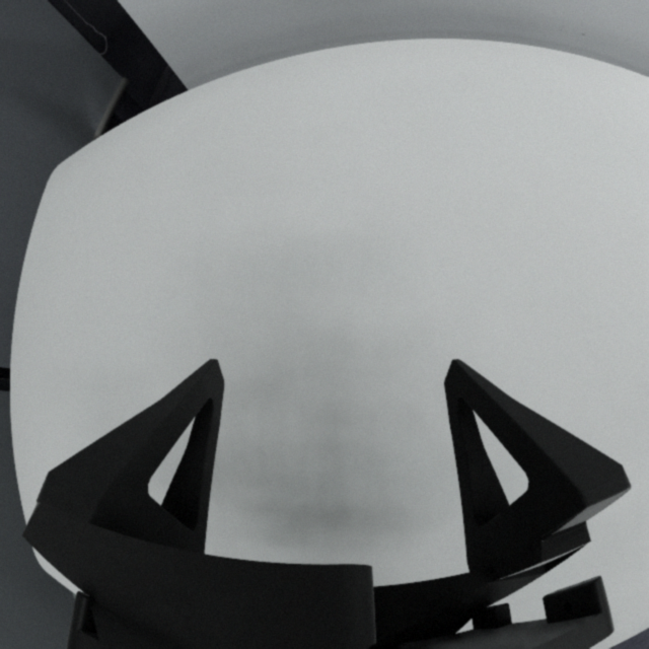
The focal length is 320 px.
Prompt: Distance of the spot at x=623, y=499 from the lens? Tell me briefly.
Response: The estimated depth of the spot at x=623, y=499 from the camera is 148 millimeters.

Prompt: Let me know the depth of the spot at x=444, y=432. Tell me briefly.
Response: Along the camera's viewing axis, the spot at x=444, y=432 is 197 millimeters out.

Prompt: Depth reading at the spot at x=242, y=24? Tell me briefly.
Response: From where the picture was taken, the spot at x=242, y=24 is about 473 millimeters away.

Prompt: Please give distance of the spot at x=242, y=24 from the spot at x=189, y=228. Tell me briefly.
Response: The spot at x=189, y=228 lies at a distance from the spot at x=242, y=24 of about 624 millimeters.

